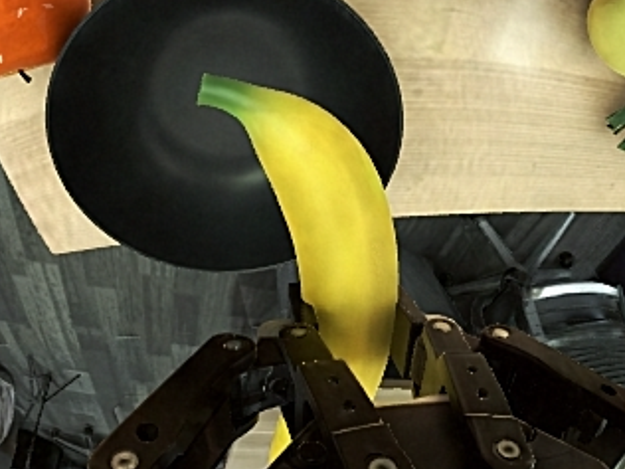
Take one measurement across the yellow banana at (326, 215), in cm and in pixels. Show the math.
Real size ≈ 3.4 cm
Endpoints: (290, 235), (383, 186)
Size in the image = √((383 − 290)² + (235 − 186)²) = 105 px
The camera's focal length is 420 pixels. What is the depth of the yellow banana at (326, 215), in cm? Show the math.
Depth = focal length × real size ÷ size in the image = 420 × 3.4 ÷ 105 = 13.6 cm
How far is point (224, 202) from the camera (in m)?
0.259
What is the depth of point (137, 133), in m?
0.224
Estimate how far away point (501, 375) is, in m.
0.116
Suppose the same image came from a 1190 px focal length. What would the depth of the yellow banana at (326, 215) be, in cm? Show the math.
Depth = focal length × real size ÷ size in the image = 1190 × 3.4 ÷ 105 = 38.5 cm
